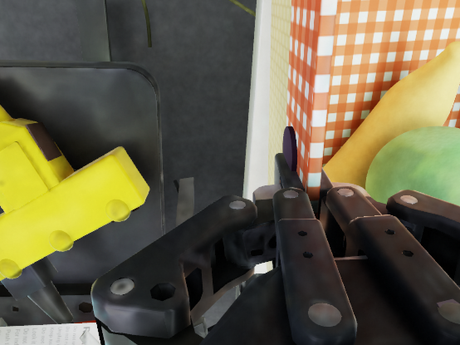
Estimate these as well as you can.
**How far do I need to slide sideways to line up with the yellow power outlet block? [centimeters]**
12.7 cm to the left

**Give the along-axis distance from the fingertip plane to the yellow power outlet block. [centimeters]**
3.2 cm

